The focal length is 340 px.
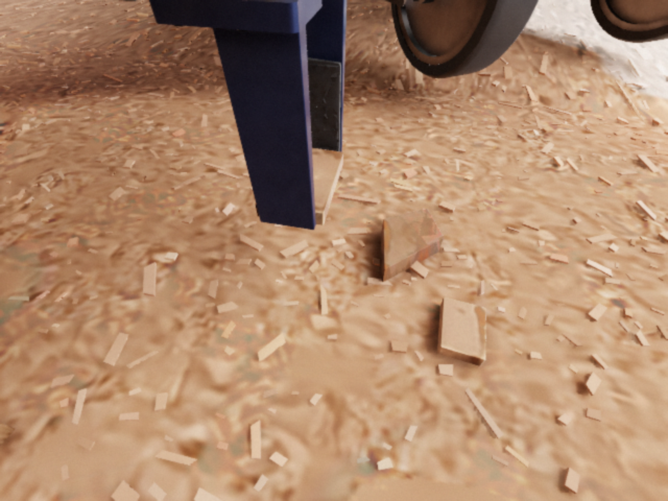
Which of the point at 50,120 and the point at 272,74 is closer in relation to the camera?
the point at 272,74

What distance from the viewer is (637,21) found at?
0.443 m

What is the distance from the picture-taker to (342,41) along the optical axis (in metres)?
0.158

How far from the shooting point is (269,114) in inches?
4.71

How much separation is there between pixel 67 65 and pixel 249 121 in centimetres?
48.1

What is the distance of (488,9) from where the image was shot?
0.906ft

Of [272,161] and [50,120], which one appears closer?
[272,161]

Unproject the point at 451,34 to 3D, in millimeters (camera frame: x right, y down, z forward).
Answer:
(112, -206, 328)

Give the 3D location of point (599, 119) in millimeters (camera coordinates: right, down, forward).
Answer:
(279, -138, 361)

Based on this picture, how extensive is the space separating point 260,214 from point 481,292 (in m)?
0.141

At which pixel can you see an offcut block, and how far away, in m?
(399,244), 0.220 m

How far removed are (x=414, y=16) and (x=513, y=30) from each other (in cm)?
11.9

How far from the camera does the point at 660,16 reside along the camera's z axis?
42.1cm

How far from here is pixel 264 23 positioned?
81mm

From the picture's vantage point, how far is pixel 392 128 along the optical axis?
0.343 m

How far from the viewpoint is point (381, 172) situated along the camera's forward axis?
0.957ft

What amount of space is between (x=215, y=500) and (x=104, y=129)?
34.3 centimetres

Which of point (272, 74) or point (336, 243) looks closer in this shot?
point (272, 74)
